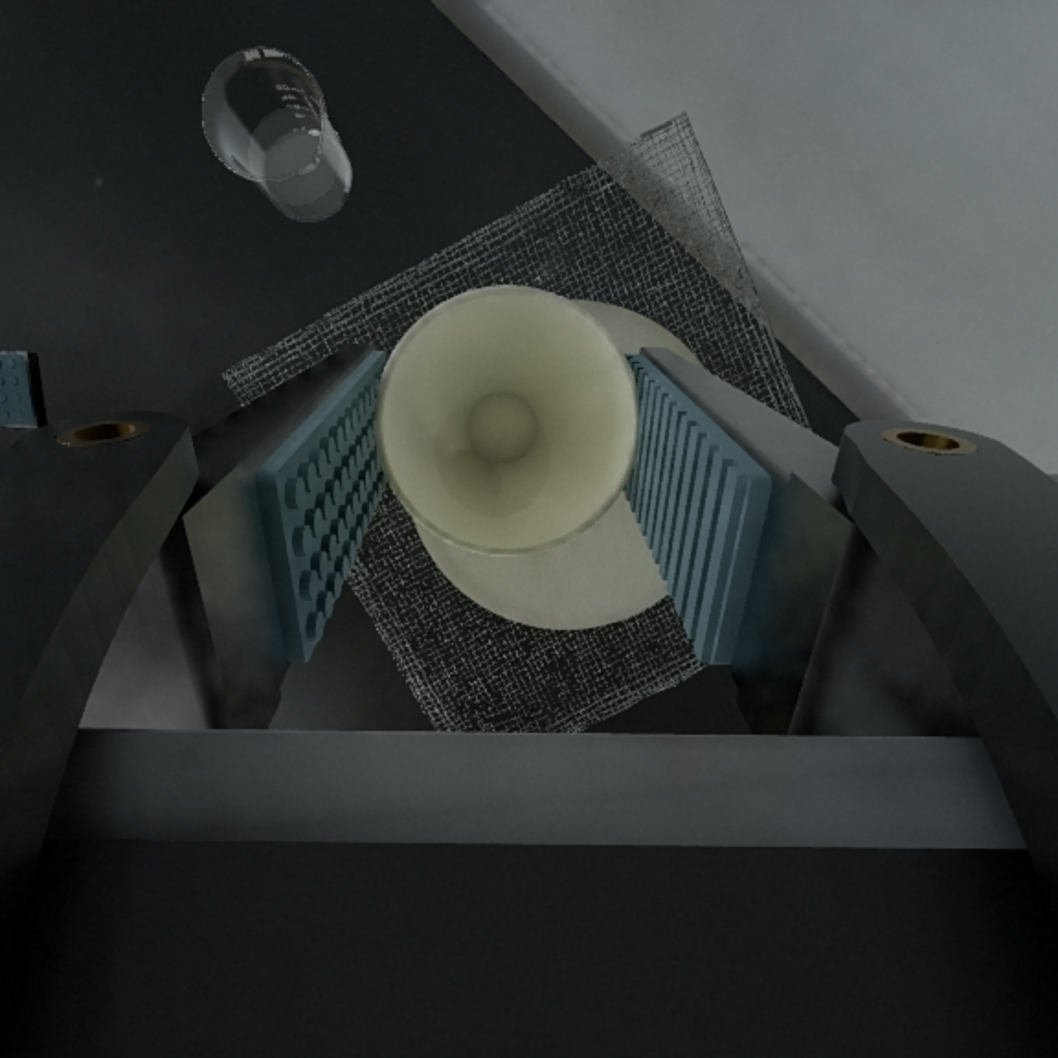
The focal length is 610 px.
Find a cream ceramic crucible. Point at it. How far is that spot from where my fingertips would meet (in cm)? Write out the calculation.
Where the fingertips would meet: at (507, 411), depth ≈ 11.3 cm
Cream ceramic crucible: at (482, 405), depth ≈ 13.7 cm
Forward = object depth − fingertip depth = 13.7 − 11.3 = 2.4 cm
Right of the fingertips ≈ -0.5 cm
Down from the fingertips ≈ -0.6 cm
Straight-line distance = √(forward² + right² + down²) = √(2.4² + (-0.5)² + (-0.6)²) = 2.5 cm
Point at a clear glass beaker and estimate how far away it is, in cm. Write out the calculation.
Location: (307, 173)
Edges: (239, 176), (322, 93)
Span in the image = √((322 − 239)² + (176 − 93)²) = 117 px
Physical span ≈ 4.8 cm
Distance from the camera = focal length × physical span / span in the image = 610 × 4.8 / 117 = 25.0 cm
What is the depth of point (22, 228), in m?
0.320
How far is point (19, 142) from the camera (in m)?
0.314
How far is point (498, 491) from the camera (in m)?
0.132
